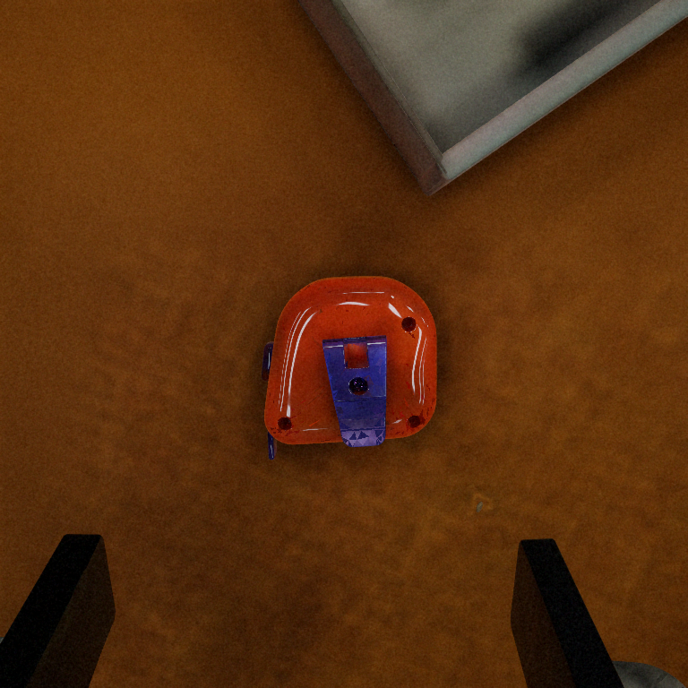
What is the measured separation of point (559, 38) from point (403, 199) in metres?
0.072

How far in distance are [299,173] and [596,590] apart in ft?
0.621

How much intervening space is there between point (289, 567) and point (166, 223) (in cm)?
13.5

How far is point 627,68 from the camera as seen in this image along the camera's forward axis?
0.734 feet

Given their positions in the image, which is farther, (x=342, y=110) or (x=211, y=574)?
(x=211, y=574)

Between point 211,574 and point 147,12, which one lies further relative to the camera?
point 211,574

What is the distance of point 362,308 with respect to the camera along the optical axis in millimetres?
200

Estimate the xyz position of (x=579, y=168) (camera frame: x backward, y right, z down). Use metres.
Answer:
(-0.228, 0.081, -0.061)

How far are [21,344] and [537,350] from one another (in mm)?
187

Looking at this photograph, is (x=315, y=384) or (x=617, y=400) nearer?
(x=315, y=384)

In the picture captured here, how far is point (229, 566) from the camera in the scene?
25.0cm

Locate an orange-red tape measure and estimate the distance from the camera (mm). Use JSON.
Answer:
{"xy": [337, 368], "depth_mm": 198}

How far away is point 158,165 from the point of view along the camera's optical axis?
0.229 m

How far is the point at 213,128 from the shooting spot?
0.227 meters

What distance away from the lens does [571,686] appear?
101 millimetres

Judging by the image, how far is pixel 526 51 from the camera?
0.219m

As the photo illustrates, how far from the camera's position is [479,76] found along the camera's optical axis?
0.722 feet

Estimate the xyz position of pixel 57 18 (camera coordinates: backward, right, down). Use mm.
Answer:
(-225, -97, -111)
